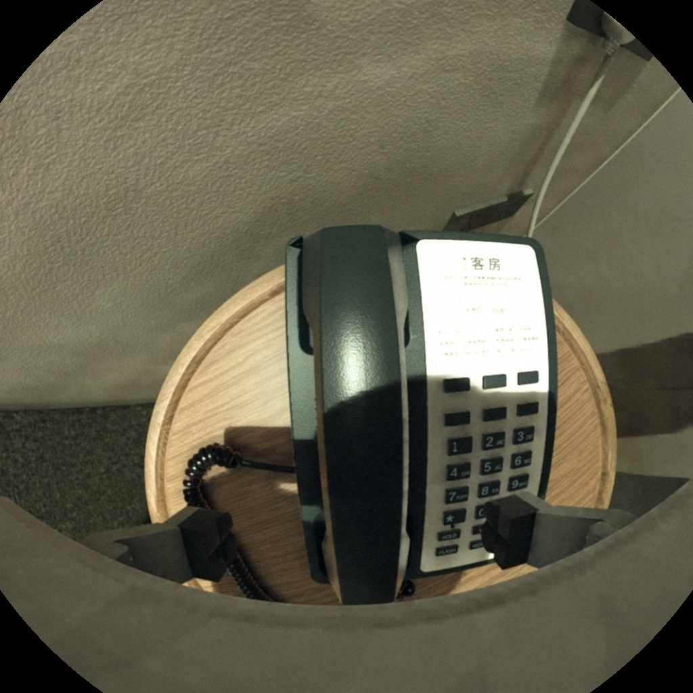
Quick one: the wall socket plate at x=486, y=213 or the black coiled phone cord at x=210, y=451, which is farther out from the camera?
The wall socket plate.

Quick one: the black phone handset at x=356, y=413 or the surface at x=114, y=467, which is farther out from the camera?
The surface at x=114, y=467.

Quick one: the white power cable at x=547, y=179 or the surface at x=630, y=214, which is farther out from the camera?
The surface at x=630, y=214.

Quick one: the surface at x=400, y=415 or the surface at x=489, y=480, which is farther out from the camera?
The surface at x=489, y=480.

